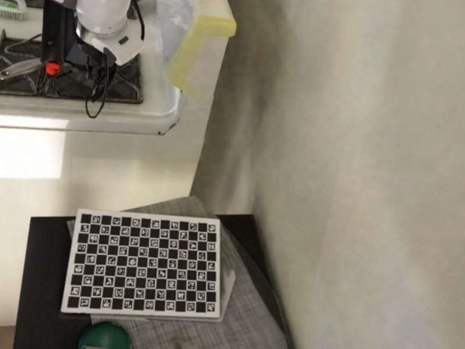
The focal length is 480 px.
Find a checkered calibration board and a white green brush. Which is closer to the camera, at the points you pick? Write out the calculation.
Checkered calibration board: pixel (110, 253), depth ≈ 94.5 cm
White green brush: pixel (21, 11), depth ≈ 125.7 cm
Depths: 94.5 < 125.7
Closer to the camera: checkered calibration board
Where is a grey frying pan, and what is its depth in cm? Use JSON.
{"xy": [26, 66], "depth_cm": 94.1}
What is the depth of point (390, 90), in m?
0.681
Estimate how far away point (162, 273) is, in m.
0.951
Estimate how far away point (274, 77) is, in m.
1.113
